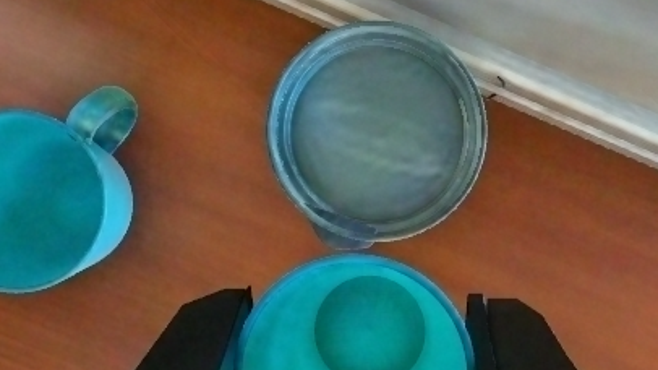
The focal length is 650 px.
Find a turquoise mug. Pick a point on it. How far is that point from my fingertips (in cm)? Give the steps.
Where the fingertips would meet: at (358, 329), depth ≈ 13.1 cm
Turquoise mug: at (54, 206), depth ≈ 24.5 cm
Forward = object depth − fingertip depth = 24.5 − 13.1 = 11.4 cm
Right of the fingertips ≈ -11.9 cm
Down from the fingertips ≈ -2.7 cm
Distance = √(forward² + right² + down²) = √(11.4² + (-11.9)² + (-2.7)²) = 16.7 cm
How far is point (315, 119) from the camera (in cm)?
19.9
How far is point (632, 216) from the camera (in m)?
0.252
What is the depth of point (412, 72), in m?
0.199
